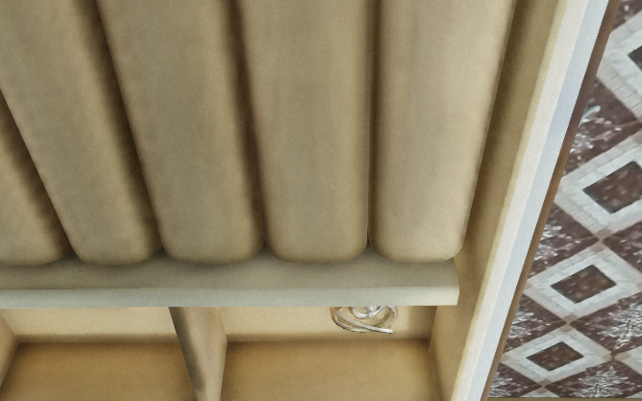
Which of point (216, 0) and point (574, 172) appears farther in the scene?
point (574, 172)

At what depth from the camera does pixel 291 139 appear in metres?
0.080

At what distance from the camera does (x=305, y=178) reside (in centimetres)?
8.4

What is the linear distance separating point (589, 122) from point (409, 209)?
1013 millimetres

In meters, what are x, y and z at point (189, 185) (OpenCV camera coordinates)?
(-0.018, -0.002, 0.085)

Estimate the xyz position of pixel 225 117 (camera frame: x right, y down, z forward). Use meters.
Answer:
(-0.012, -0.011, 0.079)

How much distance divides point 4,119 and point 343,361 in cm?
8.3

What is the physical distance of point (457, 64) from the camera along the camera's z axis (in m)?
0.072

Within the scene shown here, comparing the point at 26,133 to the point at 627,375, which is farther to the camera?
the point at 627,375

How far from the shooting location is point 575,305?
132.3 cm

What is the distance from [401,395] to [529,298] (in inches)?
50.17

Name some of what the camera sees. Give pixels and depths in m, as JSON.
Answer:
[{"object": "earring", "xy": [345, 325], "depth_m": 0.131}]

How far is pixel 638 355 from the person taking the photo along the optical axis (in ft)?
4.755

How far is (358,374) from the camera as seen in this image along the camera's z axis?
13.0 centimetres

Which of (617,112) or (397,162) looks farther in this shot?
(617,112)

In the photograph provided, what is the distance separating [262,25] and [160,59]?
0.51 inches

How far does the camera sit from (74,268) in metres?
0.098

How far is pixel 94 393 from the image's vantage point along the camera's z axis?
13.0cm
